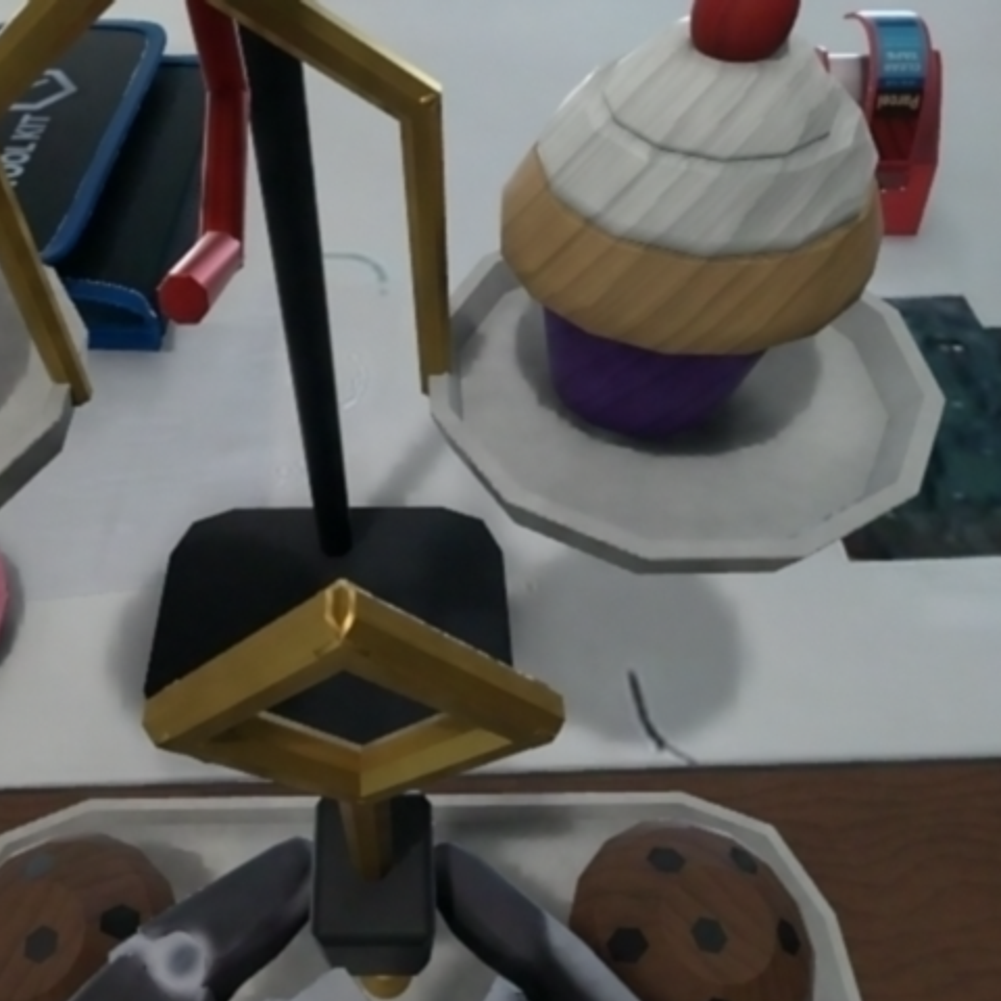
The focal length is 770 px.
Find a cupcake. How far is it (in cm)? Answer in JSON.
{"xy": [728, 197], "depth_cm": 8.3}
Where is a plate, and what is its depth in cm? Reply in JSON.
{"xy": [714, 482], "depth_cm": 11.3}
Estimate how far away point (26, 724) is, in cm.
26.5
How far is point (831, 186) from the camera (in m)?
0.09
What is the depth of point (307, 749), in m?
0.07
